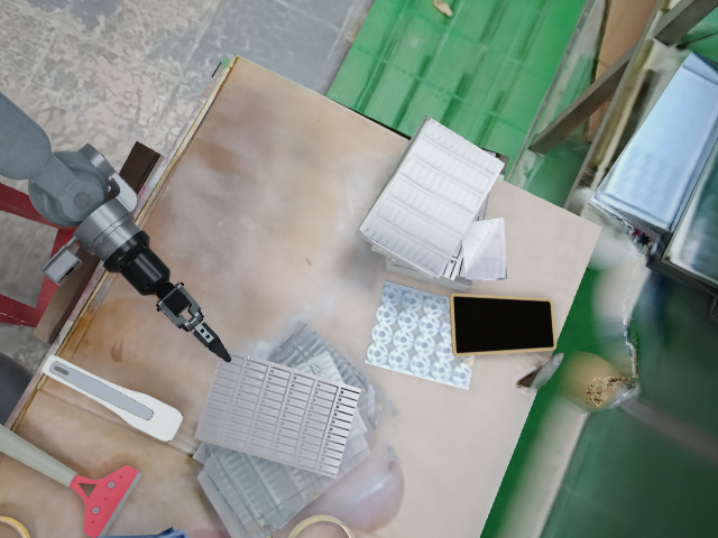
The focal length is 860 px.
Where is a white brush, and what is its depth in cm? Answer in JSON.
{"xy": [146, 410], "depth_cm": 113.9}
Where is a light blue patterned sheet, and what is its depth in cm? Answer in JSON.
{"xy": [412, 335], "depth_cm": 124.5}
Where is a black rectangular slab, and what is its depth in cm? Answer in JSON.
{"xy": [523, 318], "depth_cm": 126.4}
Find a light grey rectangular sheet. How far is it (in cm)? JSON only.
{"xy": [259, 397], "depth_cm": 111.9}
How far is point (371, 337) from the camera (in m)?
1.236
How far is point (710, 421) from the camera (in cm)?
135.0
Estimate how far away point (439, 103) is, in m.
2.001
